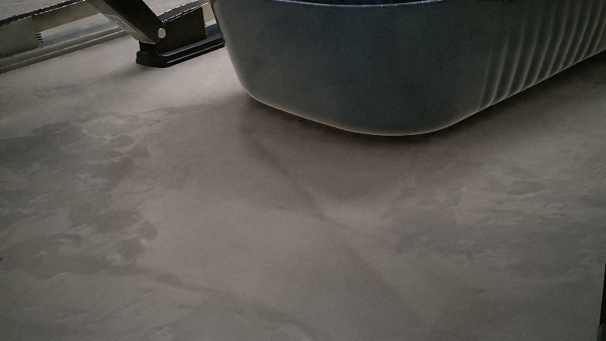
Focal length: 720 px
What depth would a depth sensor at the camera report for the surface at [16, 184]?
328 mm
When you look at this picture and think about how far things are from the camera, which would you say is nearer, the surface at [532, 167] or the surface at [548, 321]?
The surface at [548, 321]
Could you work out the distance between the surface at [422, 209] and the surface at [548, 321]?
76 mm
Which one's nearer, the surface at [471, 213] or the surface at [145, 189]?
The surface at [471, 213]
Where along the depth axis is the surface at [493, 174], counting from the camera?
296 mm
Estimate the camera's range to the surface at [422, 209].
275 mm
